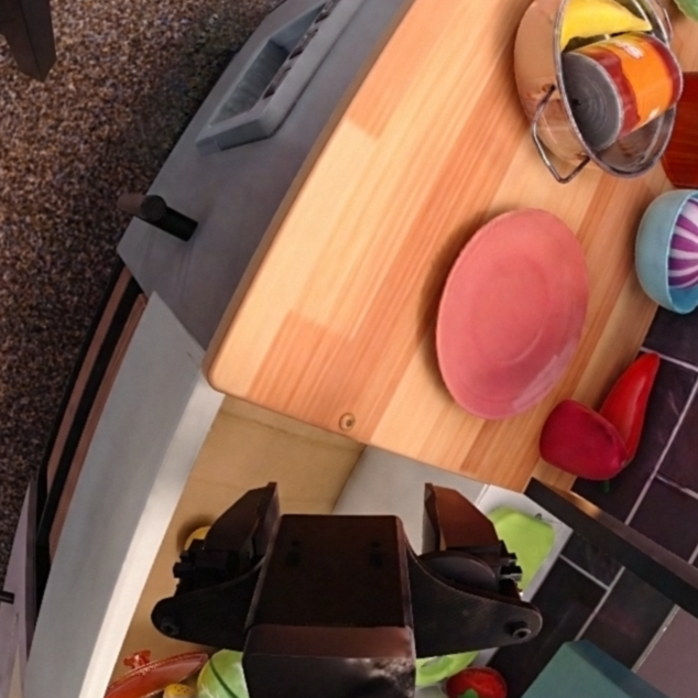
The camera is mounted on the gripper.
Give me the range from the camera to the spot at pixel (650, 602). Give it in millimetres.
265 mm
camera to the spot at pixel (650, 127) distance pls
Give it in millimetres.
223 mm
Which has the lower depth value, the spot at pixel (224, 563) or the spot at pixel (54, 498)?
the spot at pixel (224, 563)
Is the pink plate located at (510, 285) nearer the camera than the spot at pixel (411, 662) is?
nope
